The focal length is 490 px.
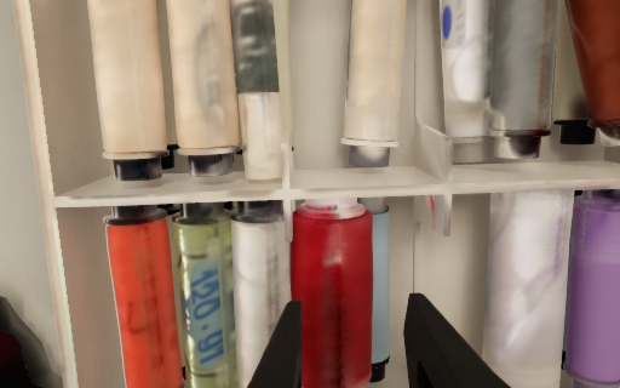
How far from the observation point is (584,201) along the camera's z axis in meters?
0.124

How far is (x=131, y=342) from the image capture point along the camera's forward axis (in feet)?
0.397

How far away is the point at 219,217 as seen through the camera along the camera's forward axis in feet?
0.387

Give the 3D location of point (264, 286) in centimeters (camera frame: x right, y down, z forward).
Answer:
(-1.1, 2.3, 11.9)

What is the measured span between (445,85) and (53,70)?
9.7 centimetres

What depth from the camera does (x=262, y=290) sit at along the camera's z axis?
11.9 cm

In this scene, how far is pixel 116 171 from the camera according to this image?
0.115 meters

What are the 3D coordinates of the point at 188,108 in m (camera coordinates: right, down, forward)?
(-0.028, -0.019, 0.110)

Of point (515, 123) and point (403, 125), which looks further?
point (403, 125)

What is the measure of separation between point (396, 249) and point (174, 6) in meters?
0.090

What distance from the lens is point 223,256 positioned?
0.120m

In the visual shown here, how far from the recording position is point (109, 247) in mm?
118

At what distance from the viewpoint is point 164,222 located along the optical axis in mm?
122

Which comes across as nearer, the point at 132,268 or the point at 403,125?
the point at 132,268

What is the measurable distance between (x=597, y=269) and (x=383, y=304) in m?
0.056

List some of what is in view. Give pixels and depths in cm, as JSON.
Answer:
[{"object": "grey thread spool", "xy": [515, 125], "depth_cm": 11.5}, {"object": "orange thread spool", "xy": [144, 260], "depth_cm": 11.8}, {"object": "cream thread spool", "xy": [194, 50], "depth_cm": 10.8}, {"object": "yellow-green thread spool", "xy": [213, 365], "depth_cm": 12.3}, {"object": "beige thread spool", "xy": [368, 21], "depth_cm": 11.9}]

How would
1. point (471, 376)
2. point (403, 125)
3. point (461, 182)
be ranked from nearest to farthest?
point (471, 376) → point (461, 182) → point (403, 125)

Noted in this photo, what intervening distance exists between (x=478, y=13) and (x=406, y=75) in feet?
0.083
